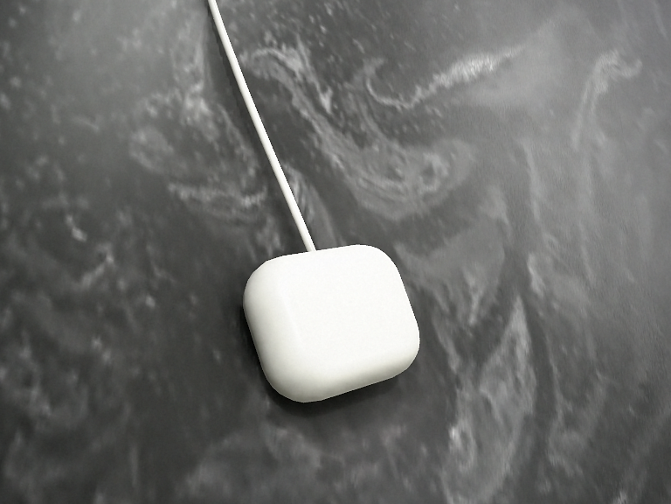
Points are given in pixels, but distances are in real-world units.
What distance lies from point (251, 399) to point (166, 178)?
7.0 centimetres

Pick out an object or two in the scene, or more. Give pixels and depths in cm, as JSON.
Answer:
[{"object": "white charging case", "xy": [308, 346], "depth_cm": 26.4}, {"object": "white charging cable", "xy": [278, 170], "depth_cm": 30.0}]

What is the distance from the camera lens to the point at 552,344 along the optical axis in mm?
385

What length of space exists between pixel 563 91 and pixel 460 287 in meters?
0.16

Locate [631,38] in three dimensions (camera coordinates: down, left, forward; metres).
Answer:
(-0.126, -0.176, 0.554)

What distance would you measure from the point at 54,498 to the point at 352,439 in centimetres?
10.1

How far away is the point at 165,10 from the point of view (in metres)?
0.30

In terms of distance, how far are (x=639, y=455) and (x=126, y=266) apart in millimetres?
250

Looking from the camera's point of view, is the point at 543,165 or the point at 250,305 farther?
the point at 543,165

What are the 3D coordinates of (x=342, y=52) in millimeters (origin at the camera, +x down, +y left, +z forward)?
(-77, -3, 359)

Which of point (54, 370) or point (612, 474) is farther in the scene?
point (612, 474)

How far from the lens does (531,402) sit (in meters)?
0.36

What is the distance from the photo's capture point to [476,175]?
1.285ft

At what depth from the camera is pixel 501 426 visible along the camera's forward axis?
344 mm

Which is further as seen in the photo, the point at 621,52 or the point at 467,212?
the point at 621,52

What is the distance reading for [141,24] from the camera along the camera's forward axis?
0.966ft

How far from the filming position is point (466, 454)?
0.33m

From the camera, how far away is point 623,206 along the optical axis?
471mm
